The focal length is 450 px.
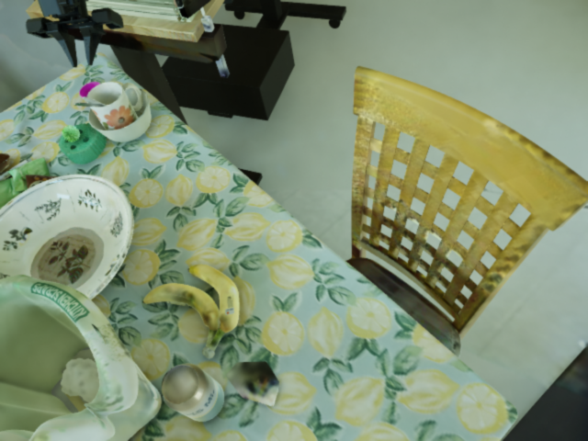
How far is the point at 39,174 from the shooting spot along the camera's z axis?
1042 millimetres

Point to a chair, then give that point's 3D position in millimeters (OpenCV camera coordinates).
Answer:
(488, 141), at (310, -125, 716)

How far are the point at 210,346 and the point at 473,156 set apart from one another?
54.2 cm

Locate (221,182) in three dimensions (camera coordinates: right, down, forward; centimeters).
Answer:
(-15.6, -8.3, 97.2)

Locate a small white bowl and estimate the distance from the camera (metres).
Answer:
(134, 127), 1.026 metres

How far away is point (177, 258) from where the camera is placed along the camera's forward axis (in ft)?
2.903

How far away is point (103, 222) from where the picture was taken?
3.086 ft

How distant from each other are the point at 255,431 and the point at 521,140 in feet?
1.979

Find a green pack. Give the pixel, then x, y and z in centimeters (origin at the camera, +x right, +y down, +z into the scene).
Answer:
[37,167], at (-60.2, -12.4, 105.3)

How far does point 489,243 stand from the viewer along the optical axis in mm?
798

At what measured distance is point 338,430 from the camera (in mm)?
683

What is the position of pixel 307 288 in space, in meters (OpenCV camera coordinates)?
(0.024, 0.124, 0.813)

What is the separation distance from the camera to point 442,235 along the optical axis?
2.953 ft

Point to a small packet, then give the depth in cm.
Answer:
(259, 374), 74.1 cm

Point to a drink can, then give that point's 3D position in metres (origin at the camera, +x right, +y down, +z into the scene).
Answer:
[208, 395], at (-0.124, 0.254, 0.650)

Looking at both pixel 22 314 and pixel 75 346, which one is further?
pixel 75 346

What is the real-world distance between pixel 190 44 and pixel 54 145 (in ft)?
1.516

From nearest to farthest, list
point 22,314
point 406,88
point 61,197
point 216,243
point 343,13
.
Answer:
point 22,314, point 406,88, point 216,243, point 61,197, point 343,13

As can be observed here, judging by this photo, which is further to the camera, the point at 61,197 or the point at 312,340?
the point at 61,197

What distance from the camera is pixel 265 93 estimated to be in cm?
184.2

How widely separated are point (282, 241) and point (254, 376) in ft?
0.845

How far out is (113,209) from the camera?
932mm

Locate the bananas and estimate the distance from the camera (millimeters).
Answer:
[198,299], 792 millimeters
